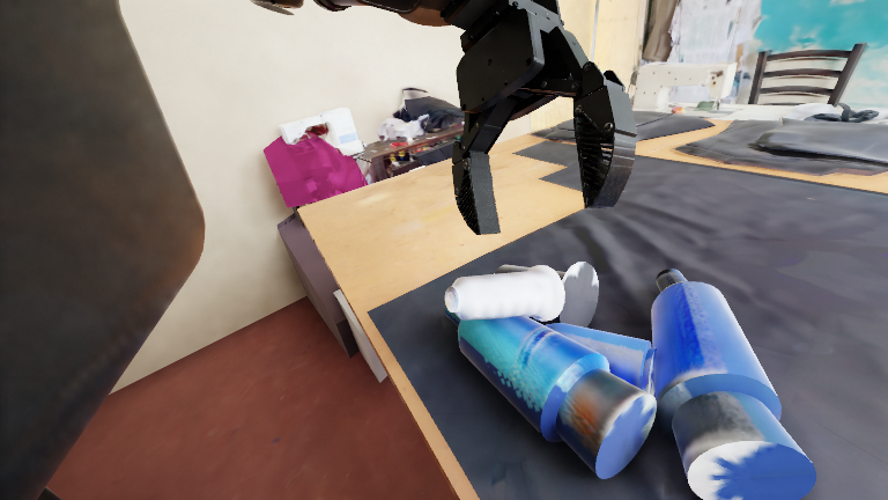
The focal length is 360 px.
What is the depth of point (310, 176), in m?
1.787
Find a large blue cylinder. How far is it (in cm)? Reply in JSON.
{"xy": [722, 453], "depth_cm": 22.5}
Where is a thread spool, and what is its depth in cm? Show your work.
Pixel: (542, 298)
Edge pixels: (445, 293), (565, 293)
Size in pixels = 565 − 445 = 120 px
Actual size ≈ 12.3 cm
Distance from the camera = focal length × actual size ÷ size in pixels = 360 × 12.3 ÷ 120 = 36.9 cm
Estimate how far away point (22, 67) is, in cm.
8.0
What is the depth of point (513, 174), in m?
0.898
